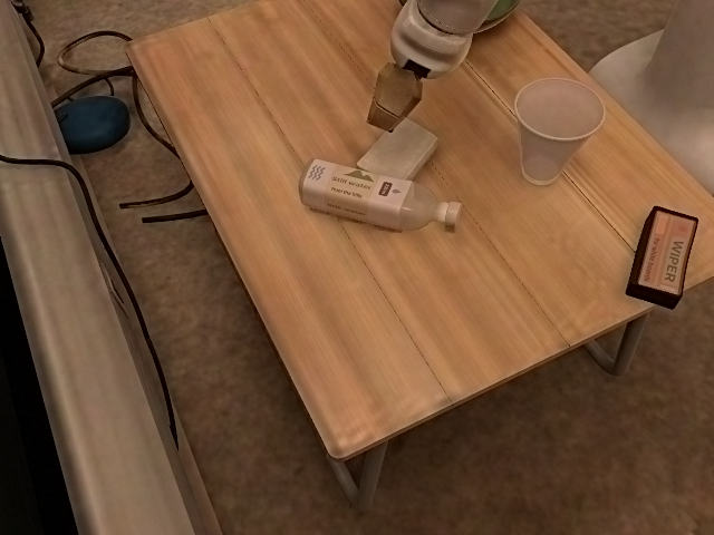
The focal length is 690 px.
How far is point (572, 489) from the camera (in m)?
1.149
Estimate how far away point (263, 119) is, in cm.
103.3
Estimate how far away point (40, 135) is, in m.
1.083
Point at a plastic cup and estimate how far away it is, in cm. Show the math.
Location: (573, 117)
Opposite edges: (519, 156), (582, 82)
Size in pixels = √((582 − 519)² + (156 − 82)²) = 97 px
Physical size ≈ 11.9 cm
Depth = focal length × physical size ÷ size in pixels = 690 × 11.9 ÷ 97 = 84.6 cm
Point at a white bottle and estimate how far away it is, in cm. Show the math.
Location: (341, 193)
Opposite edges: (299, 180), (445, 215)
Size in pixels = √((445 − 299)² + (215 − 180)²) = 150 px
Physical size ≈ 19.4 cm
Depth = focal length × physical size ÷ size in pixels = 690 × 19.4 ÷ 150 = 89.2 cm
